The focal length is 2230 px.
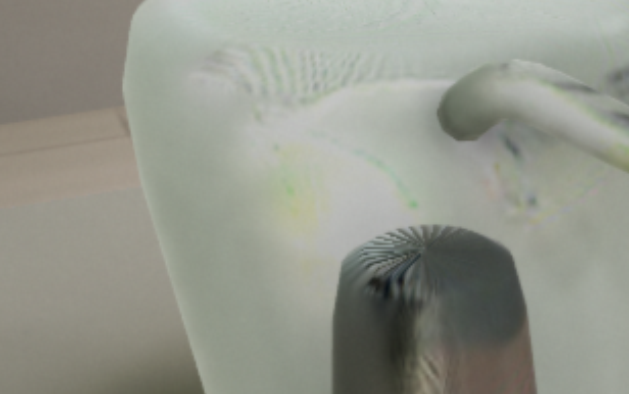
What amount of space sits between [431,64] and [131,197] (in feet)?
1.402

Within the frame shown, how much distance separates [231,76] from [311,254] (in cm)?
3.7

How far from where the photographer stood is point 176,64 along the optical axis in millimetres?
433

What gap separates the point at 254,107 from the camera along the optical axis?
41.8 centimetres

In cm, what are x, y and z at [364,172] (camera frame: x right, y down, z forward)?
(0.9, -0.4, 41.0)

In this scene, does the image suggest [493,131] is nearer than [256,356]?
Yes

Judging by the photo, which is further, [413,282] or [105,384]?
[105,384]

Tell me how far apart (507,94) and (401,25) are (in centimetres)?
4.5

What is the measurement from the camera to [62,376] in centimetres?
69.7

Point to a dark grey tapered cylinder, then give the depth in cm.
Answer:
(440, 333), 35.3 cm

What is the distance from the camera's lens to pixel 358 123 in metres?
0.410

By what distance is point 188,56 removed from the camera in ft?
1.421

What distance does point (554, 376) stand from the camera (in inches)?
16.80

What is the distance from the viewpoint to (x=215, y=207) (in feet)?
1.406

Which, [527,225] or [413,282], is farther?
[527,225]

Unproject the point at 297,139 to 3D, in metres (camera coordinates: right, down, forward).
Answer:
(-0.003, -0.011, 0.414)

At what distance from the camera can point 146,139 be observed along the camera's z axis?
443mm

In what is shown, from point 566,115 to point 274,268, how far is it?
6.9cm
